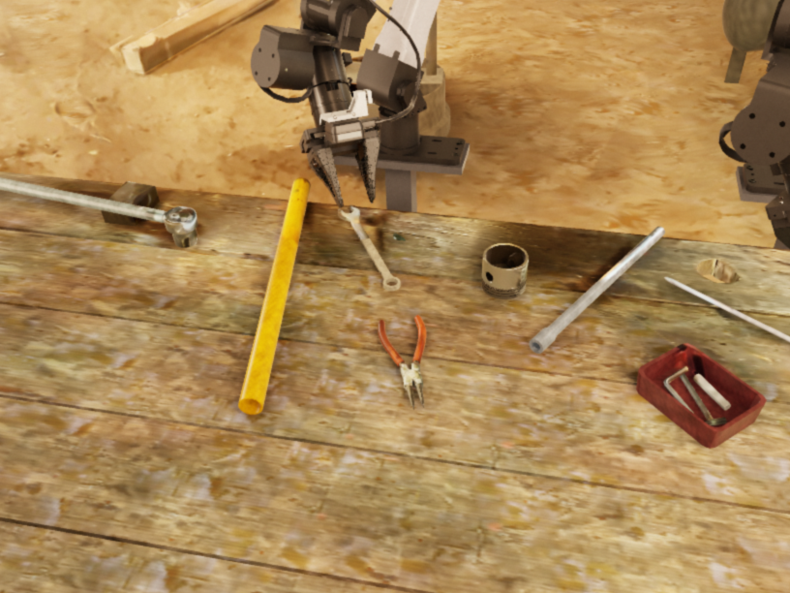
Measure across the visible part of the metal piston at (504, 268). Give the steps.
Physical size ≈ 7.1 cm
Edge pixels: (503, 299), (506, 243)
Apparent size = √((506 − 503)² + (299 − 243)²) = 56 px
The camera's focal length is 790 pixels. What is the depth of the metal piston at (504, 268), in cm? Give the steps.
Depth = focal length × physical size ÷ apparent size = 790 × 7.1 ÷ 56 = 100.2 cm
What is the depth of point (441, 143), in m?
1.24
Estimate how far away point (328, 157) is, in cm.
101.9
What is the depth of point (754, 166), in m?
1.17
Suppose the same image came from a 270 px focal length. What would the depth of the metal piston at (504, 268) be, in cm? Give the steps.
Depth = focal length × physical size ÷ apparent size = 270 × 7.1 ÷ 56 = 34.2 cm
